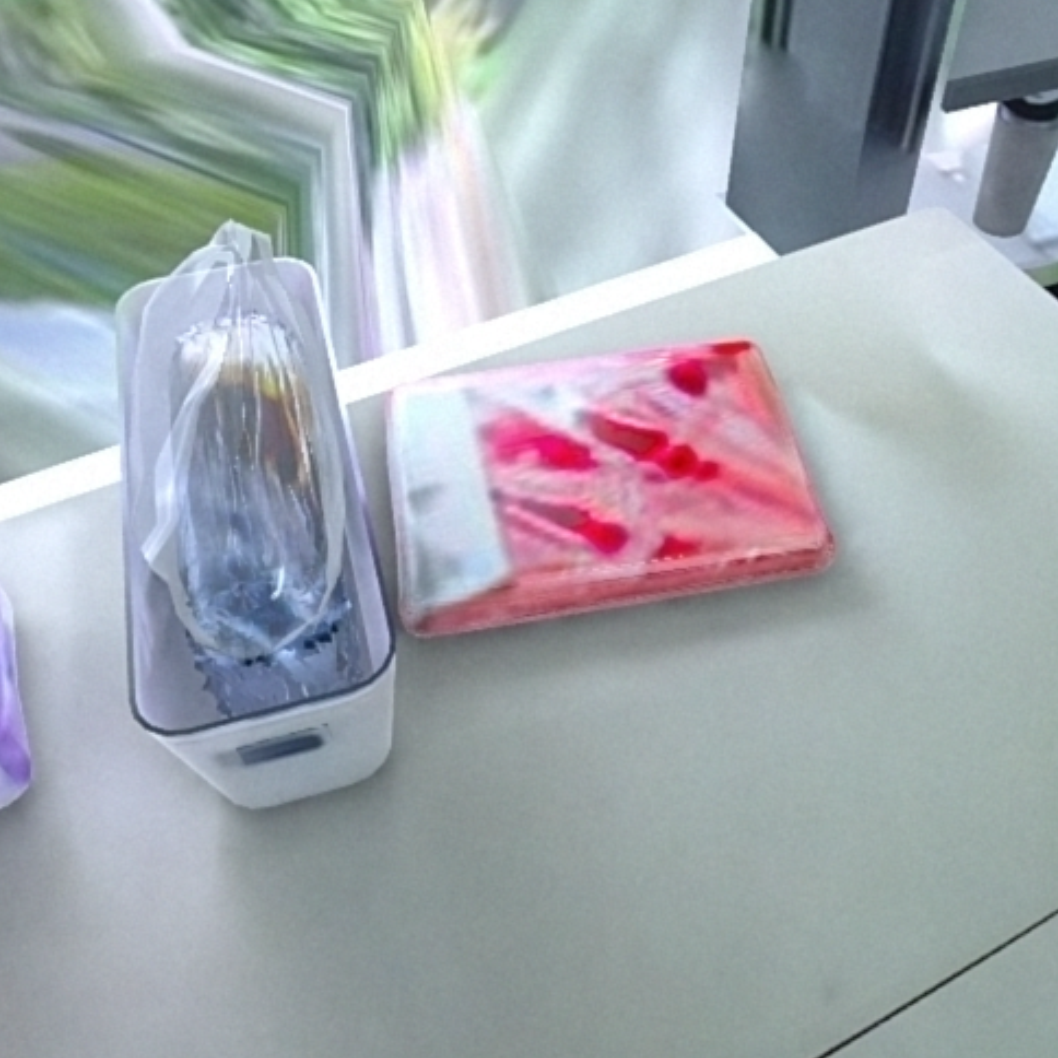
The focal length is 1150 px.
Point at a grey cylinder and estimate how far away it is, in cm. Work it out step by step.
Pixel: (1004, 184)
Opposite edges: (988, 147), (1049, 171)
Size in the image = √((1049 − 988)² + (171 − 147)²) = 66 px
Real size ≈ 7.1 cm
Depth = focal length × real size ÷ size in the image = 1150 × 7.1 ÷ 66 = 123.7 cm
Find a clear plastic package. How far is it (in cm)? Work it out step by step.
Pixel: (228, 335)
Opposite edges: (131, 476), (340, 458)
Size in the image = √((340 − 131)² + (476 − 458)²) = 210 px
Real size ≈ 8.5 cm
Depth = focal length × real size ÷ size in the image = 1150 × 8.5 ÷ 210 = 46.5 cm
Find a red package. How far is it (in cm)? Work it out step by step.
Pixel: (532, 468)
Opposite edges: (393, 512), (804, 457)
Size in the image = √((804 − 393)² + (512 − 457)²) = 415 px
Real size ≈ 21.0 cm
Depth = focal length × real size ÷ size in the image = 1150 × 21.0 ÷ 415 = 58.2 cm
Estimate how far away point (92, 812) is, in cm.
48.9
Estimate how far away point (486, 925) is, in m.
0.459
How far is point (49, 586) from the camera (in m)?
0.567
